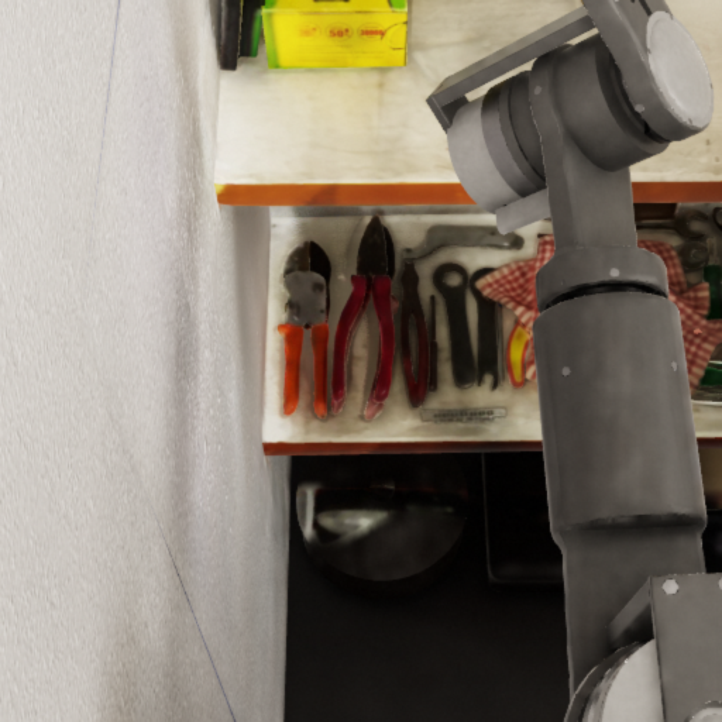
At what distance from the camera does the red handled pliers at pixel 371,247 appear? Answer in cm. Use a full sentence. The depth of the red handled pliers at pixel 371,247 is 143.5 cm.
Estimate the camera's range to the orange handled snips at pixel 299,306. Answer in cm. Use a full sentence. Seen from the camera, the orange handled snips at pixel 299,306 lie at a depth of 143.5 cm.
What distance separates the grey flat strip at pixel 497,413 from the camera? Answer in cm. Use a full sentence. The grey flat strip at pixel 497,413 lies at roughly 137.7 cm from the camera.
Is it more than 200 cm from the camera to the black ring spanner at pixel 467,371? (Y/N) N
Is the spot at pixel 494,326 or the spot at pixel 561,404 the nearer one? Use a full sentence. Checking the spot at pixel 494,326 against the spot at pixel 561,404, the one with less depth is the spot at pixel 561,404.
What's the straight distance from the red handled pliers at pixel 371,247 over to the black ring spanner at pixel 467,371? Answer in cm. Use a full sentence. Measured point to point, the red handled pliers at pixel 371,247 and the black ring spanner at pixel 467,371 are 16.4 cm apart.
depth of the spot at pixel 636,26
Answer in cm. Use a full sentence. The spot at pixel 636,26 appears at a camera distance of 75.5 cm.
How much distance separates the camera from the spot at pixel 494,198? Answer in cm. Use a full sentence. The spot at pixel 494,198 appears at a camera distance of 84.5 cm.
